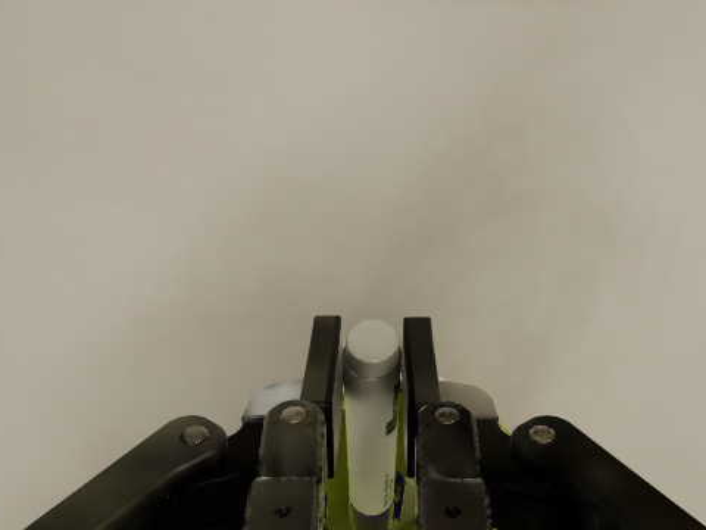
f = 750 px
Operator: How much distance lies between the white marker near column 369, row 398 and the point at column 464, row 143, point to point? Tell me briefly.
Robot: Roughly 171 millimeters in a straight line.
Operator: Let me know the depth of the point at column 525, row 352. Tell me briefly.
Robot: Around 318 millimeters.
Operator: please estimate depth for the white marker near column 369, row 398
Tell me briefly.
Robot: 184 millimeters, roughly.
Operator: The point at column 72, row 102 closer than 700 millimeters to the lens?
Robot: Yep.
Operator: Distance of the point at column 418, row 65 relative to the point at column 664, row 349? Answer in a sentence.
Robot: The distance is about 163 millimeters.
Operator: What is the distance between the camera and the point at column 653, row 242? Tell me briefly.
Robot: Somewhere near 320 millimeters.
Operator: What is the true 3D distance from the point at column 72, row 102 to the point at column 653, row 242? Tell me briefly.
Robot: roughly 261 millimeters
